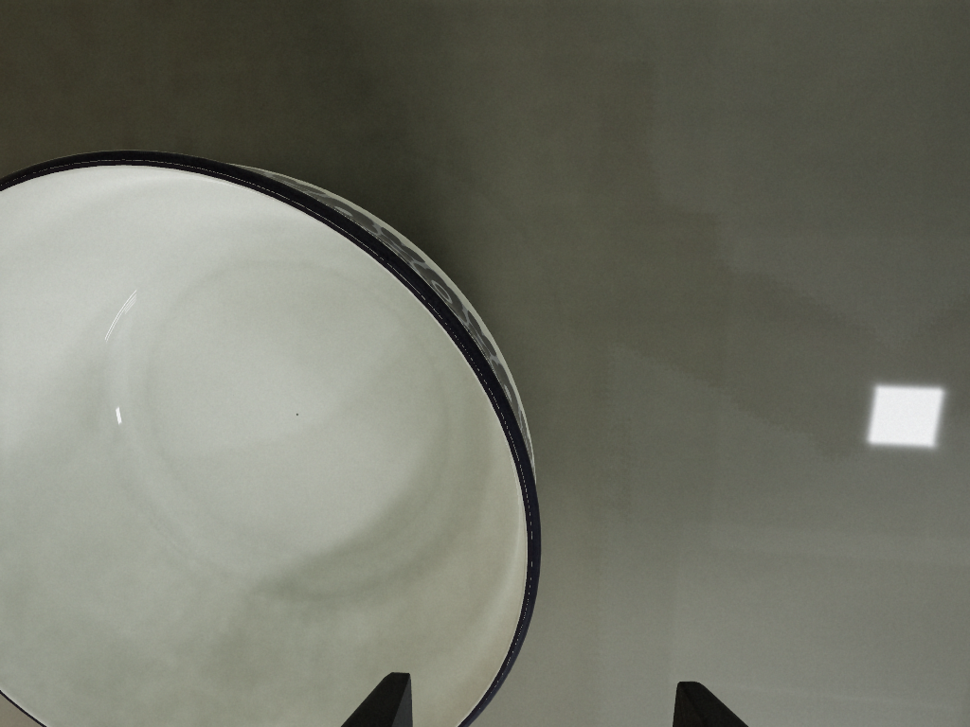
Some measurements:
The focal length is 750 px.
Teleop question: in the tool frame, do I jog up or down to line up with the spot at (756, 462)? down
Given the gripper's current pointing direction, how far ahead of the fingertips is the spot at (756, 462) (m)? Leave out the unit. 0.107
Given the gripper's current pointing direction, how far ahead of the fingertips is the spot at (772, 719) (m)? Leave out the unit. 0.105
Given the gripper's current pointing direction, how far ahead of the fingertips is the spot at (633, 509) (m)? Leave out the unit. 0.111
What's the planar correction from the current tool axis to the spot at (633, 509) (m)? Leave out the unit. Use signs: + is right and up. 0.031, -0.031
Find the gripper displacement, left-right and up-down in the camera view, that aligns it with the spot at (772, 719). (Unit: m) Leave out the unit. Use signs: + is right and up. 0.078, -0.101
